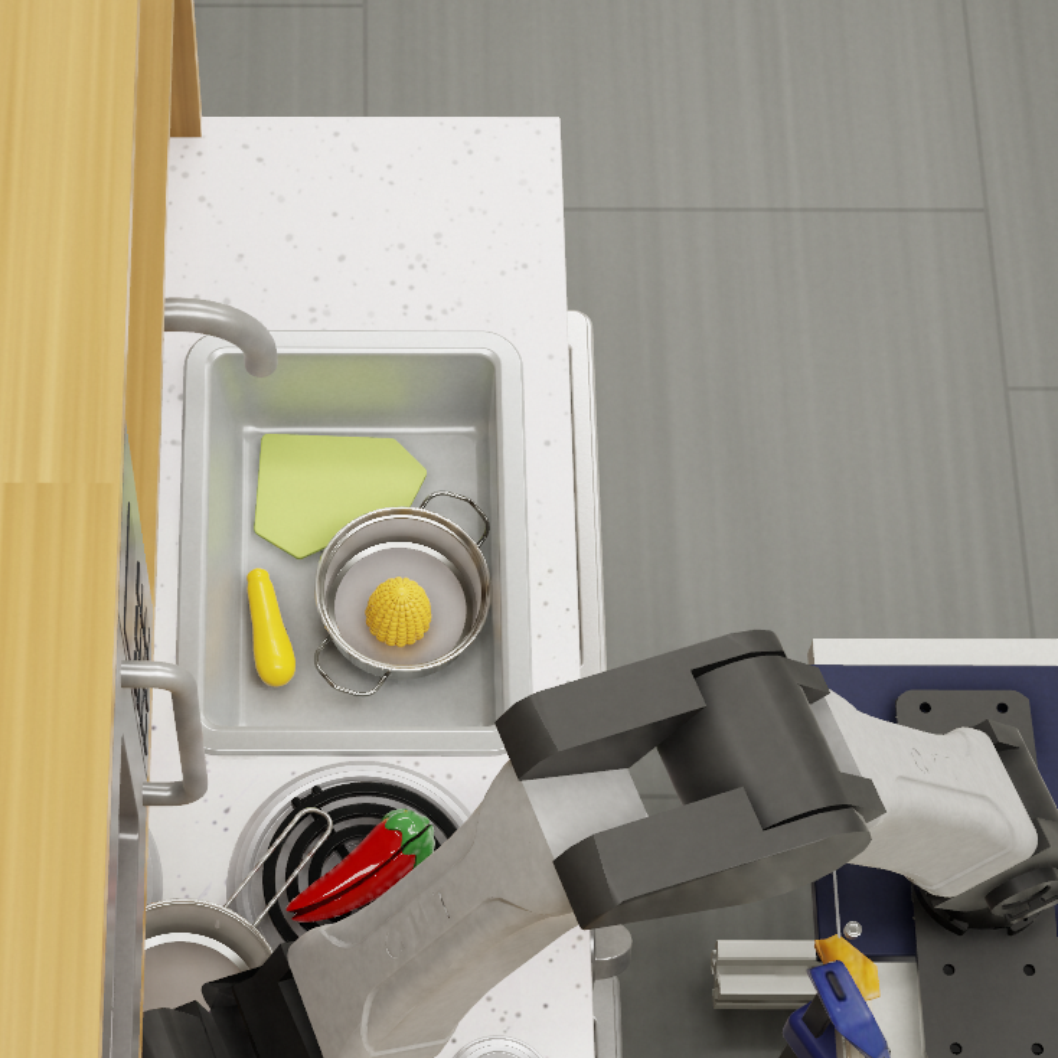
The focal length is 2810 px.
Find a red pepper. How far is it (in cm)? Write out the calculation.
Location: (404, 826)
Edges: (303, 922), (428, 818)
Apparent size = √((428 - 303)² + (922 - 818)²) = 163 px
Actual size ≈ 8.2 cm
Depth = focal length · actual size / apparent size = 2810 · 8.2 / 163 = 141.4 cm
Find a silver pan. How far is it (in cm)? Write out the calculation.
Location: (363, 551)
Edges: (314, 593), (491, 593)
Apparent size = 491 - 314 = 177 px
Actual size ≈ 9.7 cm
Depth = focal length · actual size / apparent size = 2810 · 9.7 / 177 = 154.0 cm
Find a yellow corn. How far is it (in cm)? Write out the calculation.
Location: (398, 626)
Edges: (365, 611), (430, 611)
Apparent size = 430 - 365 = 65 px
Actual size ≈ 3.7 cm
Depth = focal length · actual size / apparent size = 2810 · 3.7 / 65 = 160.0 cm
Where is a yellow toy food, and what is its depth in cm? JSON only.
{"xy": [283, 666], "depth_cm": 153.9}
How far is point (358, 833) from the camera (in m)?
1.439
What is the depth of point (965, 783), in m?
1.226
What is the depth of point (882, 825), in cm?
116.1
